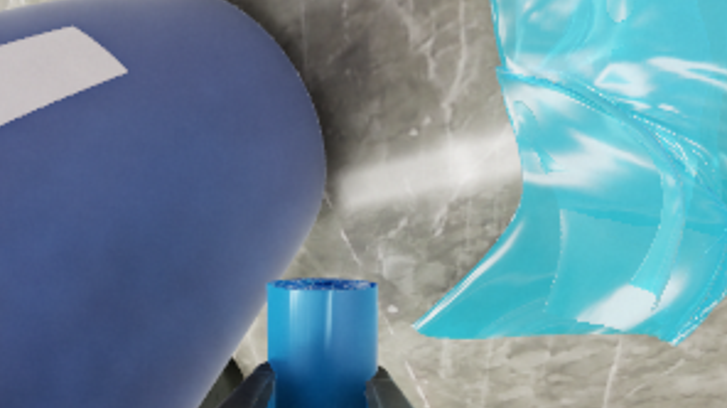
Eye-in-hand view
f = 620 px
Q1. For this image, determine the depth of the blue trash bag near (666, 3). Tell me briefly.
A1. Approximately 227 millimeters.

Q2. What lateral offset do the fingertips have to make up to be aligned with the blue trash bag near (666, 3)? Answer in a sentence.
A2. I'd say 136 millimeters right.

